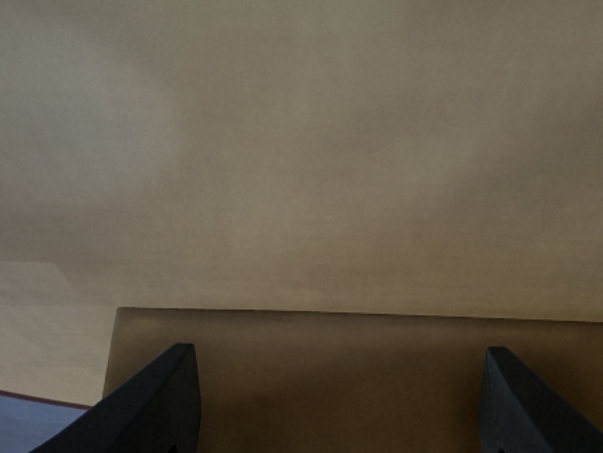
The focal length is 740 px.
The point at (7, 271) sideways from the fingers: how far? 52 mm left, more or less.
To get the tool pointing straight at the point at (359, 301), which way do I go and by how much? Jog 3 mm right and 4 mm up.
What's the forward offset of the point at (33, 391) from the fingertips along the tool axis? That'd be 41 mm.
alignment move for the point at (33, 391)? The move is 71 mm left and 41 mm down.
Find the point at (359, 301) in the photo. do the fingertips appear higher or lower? The fingertips are lower in the photo.
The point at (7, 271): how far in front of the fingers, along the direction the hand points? Estimated 10 mm.
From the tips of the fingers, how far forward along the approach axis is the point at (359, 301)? I'd say 13 mm.
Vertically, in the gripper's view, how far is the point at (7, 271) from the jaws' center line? Roughly 13 mm up.
